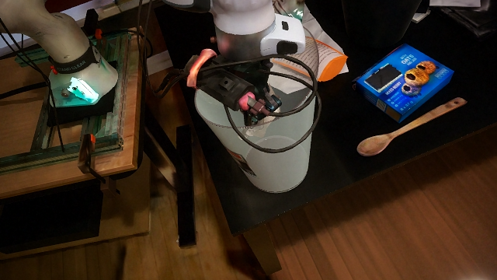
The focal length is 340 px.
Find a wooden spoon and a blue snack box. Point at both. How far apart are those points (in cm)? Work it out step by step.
Wooden spoon: at (373, 145), depth ≈ 82.6 cm
Blue snack box: at (397, 98), depth ≈ 84.6 cm
Offset in the image plane ≈ 13.3 cm
Depth offset = 84.6 − 82.6 = 2.0 cm
Distance = √(offset in the image plane² + depth offset²) = √(13.3² + 2.0²) = 13.4 cm
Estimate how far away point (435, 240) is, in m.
1.39
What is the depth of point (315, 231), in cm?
149.5
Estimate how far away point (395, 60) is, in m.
0.91
